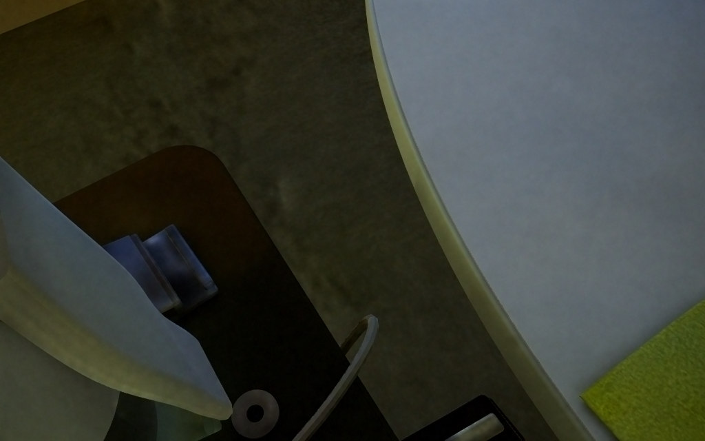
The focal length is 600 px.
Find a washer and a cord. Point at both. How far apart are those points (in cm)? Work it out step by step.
Washer: at (268, 402), depth ≈ 24.3 cm
Cord: at (371, 332), depth ≈ 24.5 cm
Offset in the image plane ≈ 5.0 cm
Depth offset = 24.5 - 24.3 = 0.2 cm
Total distance = sqrt(offset in the image plane^2 + depth offset^2) = sqrt(5.0^2 + 0.2^2) = 5.0 cm
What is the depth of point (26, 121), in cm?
131.0
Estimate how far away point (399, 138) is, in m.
0.358
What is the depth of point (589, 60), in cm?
36.1
